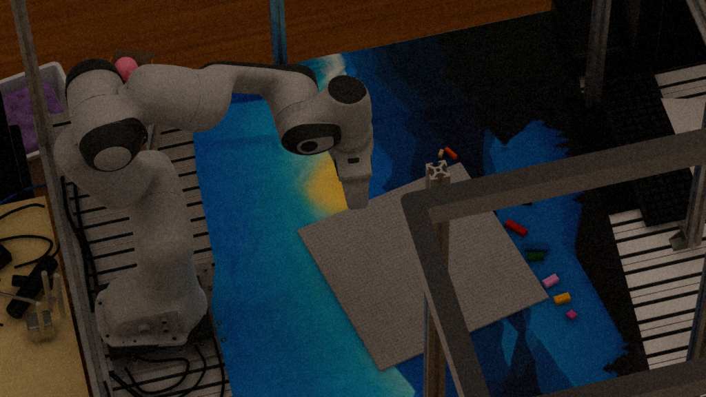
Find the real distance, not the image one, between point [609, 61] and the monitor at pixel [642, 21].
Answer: 0.13 m
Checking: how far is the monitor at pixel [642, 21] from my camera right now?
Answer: 4.94 m
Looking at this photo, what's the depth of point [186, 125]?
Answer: 4.13 m
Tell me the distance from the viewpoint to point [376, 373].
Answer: 4.63 m
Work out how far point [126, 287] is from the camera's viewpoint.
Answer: 4.59 m
